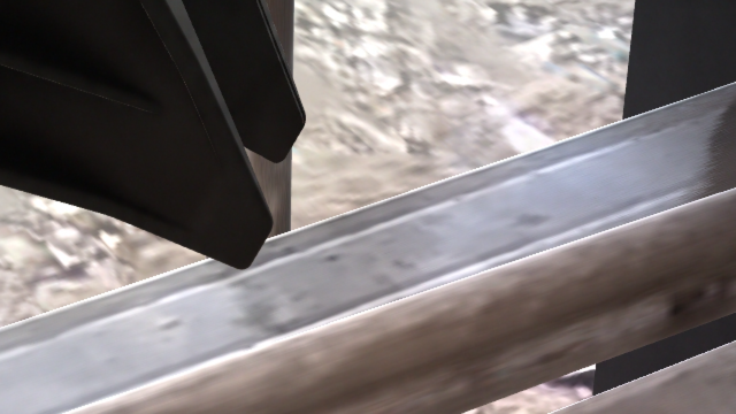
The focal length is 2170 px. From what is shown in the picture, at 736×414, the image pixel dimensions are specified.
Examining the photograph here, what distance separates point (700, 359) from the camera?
2.376 ft

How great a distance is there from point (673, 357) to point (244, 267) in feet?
2.807

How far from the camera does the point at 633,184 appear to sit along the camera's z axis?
92.9cm

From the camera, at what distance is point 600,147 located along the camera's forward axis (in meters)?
0.954

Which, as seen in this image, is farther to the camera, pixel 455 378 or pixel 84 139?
pixel 455 378

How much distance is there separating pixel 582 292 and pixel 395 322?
71 millimetres

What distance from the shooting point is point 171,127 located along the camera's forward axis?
394mm

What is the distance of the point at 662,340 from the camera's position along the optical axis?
48.88 inches

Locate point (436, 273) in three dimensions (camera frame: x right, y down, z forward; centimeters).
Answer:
(2.7, 2.6, 86.8)

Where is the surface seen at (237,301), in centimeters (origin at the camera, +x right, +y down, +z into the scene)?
(-5.1, 3.7, 84.7)

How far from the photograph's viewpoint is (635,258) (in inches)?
29.78

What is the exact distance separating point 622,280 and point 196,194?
371mm

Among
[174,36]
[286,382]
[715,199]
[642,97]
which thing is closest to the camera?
[174,36]

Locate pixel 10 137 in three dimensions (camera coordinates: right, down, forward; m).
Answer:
(-0.065, -0.013, 0.396)

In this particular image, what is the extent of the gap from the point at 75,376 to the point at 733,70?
0.455m

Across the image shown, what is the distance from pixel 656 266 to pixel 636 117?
0.228 m

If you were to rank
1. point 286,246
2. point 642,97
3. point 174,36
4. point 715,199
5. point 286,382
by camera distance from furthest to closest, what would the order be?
point 642,97, point 286,246, point 715,199, point 286,382, point 174,36

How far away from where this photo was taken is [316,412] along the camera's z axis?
691mm

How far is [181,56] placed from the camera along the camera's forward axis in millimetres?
383

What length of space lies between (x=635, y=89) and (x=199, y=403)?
0.573m

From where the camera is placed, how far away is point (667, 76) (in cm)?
117.0

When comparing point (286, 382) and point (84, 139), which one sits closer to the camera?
point (84, 139)

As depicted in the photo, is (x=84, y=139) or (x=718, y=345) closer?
(x=84, y=139)
